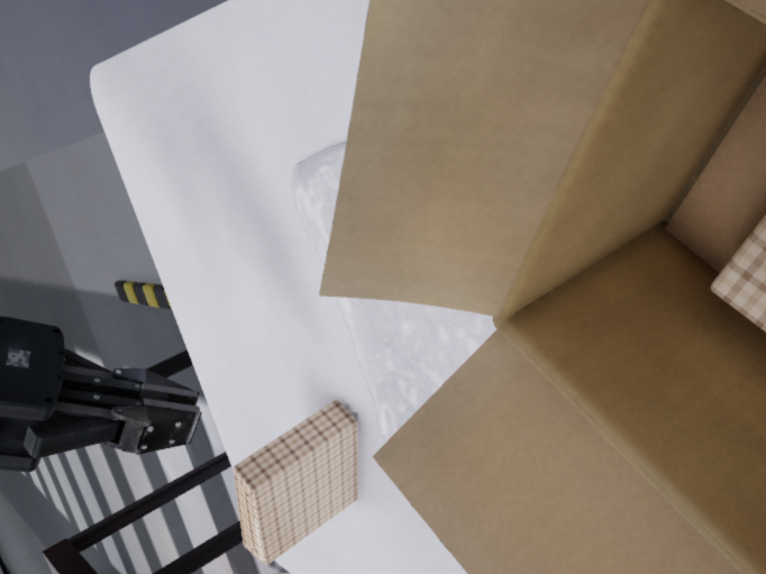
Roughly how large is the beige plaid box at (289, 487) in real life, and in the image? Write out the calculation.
Actual span ~ 11.4 cm
Edges: (240, 523), (358, 438)
Span in the image = sqrt((358 - 240)**2 + (523 - 438)**2) = 145 px
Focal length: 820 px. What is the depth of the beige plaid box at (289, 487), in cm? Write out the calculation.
Depth = focal length * actual span / span in the image = 820 * 11.4 / 145 = 64.5 cm
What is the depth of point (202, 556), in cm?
150.1
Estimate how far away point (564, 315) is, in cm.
29.7
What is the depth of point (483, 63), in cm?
21.1
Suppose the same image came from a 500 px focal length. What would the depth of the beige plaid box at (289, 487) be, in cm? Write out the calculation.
Depth = focal length * actual span / span in the image = 500 * 11.4 / 145 = 39.3 cm
